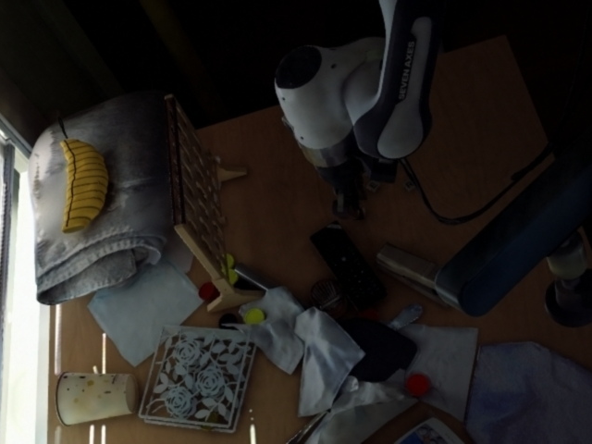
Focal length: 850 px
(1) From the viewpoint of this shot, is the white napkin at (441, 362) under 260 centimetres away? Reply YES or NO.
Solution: YES
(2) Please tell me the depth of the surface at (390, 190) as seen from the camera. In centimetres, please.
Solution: 143 centimetres
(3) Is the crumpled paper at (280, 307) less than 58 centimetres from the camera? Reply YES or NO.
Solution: NO
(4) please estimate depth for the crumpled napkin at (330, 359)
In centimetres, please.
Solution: 126 centimetres
